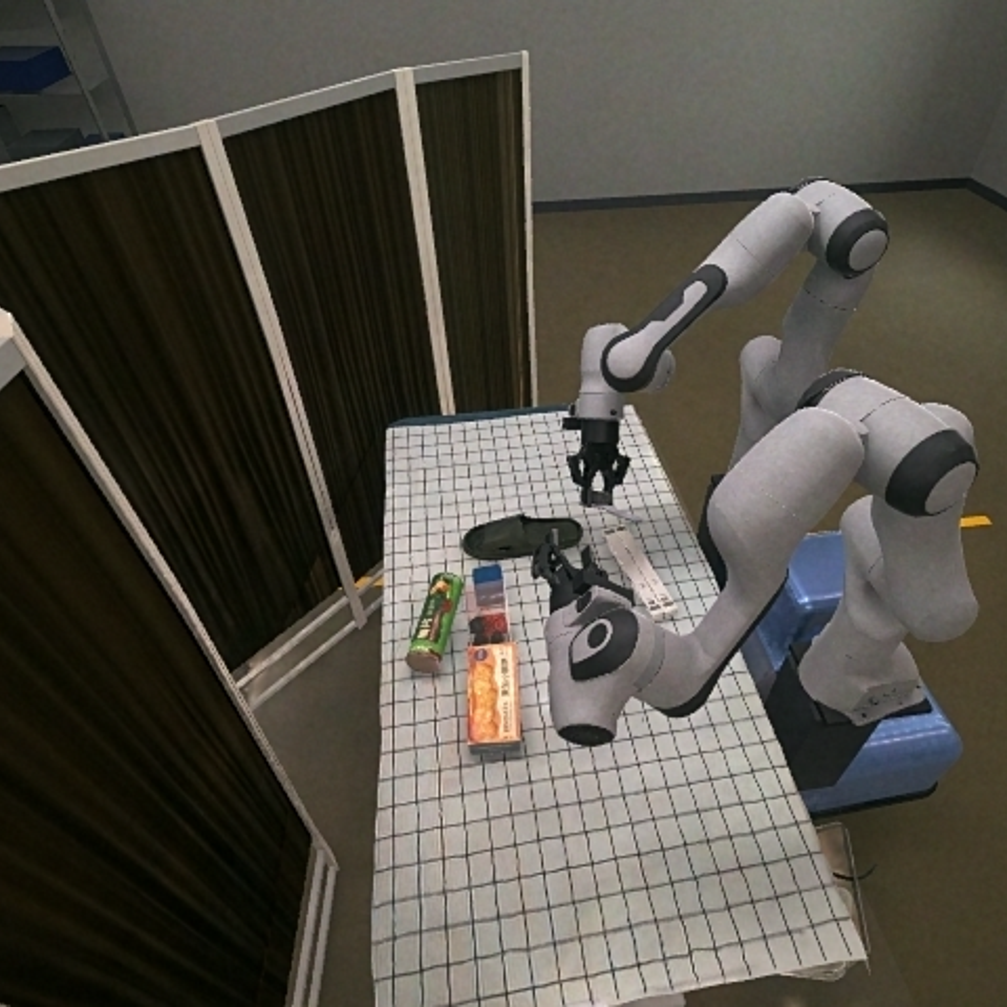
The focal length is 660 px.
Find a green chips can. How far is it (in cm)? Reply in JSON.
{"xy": [441, 624], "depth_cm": 125.8}
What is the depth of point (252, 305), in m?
1.356
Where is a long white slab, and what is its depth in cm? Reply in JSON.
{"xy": [626, 542], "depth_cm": 147.4}
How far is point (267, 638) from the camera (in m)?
1.864
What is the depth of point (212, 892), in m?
1.011
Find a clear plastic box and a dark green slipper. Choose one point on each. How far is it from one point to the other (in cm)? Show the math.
Clear plastic box: pixel (491, 624), depth ≈ 123.4 cm
Dark green slipper: pixel (487, 542), depth ≈ 143.7 cm
Offset in the image plane ≈ 14.5 cm
Depth offset = 143.7 − 123.4 = 20.3 cm
Straight-line distance = √(offset in the image plane² + depth offset²) = √(14.5² + 20.3²) = 24.9 cm
